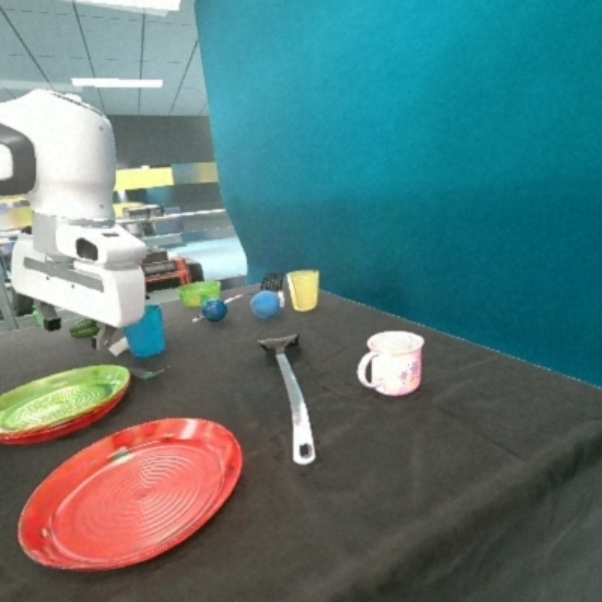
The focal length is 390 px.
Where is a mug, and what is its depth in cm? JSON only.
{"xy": [404, 370], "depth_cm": 49.1}
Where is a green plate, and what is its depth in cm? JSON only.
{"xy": [65, 407], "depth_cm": 53.7}
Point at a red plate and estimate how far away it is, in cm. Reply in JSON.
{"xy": [53, 434], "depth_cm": 46.7}
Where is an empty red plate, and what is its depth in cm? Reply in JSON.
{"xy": [118, 509], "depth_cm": 35.3}
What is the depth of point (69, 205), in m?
0.440
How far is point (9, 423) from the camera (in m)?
0.507
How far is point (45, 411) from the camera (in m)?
0.530
